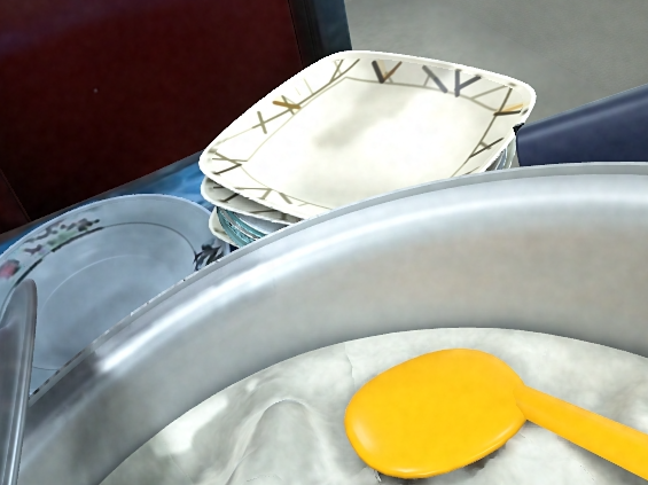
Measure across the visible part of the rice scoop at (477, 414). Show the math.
True span ≈ 11.3 cm
Endpoints: (345, 409), (614, 421)
Span in the image = √((614 − 345)² + (421 − 409)²) = 269 px
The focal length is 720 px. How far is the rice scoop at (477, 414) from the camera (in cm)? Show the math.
Distance = focal length × true span ÷ span in the image = 720 × 11.3 ÷ 269 = 30.2 cm
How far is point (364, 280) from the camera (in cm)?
35.0
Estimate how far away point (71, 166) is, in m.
0.96
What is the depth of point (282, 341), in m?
0.37
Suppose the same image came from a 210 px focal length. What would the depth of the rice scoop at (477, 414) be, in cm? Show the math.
Distance = focal length × true span ÷ span in the image = 210 × 11.3 ÷ 269 = 8.8 cm
